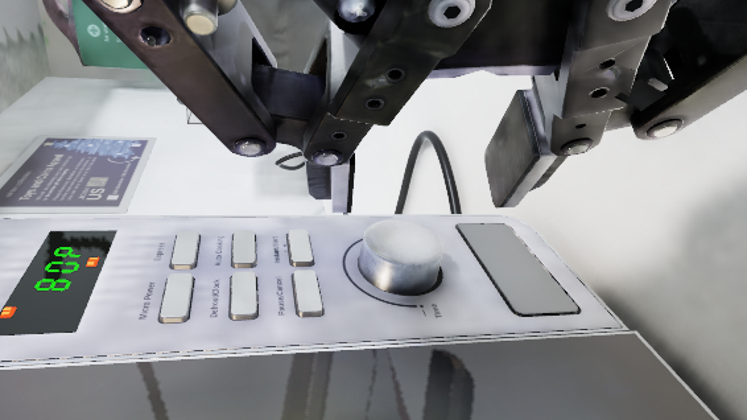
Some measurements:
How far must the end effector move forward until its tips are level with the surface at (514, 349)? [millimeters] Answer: The surface at (514, 349): 10 millimeters.
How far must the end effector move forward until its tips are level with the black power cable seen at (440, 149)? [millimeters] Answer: The black power cable seen at (440, 149): 153 millimeters.
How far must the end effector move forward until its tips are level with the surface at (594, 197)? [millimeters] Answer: The surface at (594, 197): 34 millimeters.
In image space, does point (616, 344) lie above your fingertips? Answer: No.
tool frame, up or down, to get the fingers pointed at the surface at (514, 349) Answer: To aim directly at the surface at (514, 349), the end effector must shift, in its own frame, down.
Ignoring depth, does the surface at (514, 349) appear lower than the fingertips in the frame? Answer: Yes.
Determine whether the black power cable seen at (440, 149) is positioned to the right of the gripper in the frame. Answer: yes
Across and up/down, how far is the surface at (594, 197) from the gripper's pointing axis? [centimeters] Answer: Move the gripper 8.0 centimeters right and 1.2 centimeters up.
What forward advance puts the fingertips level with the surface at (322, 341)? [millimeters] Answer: Approx. 7 millimeters.
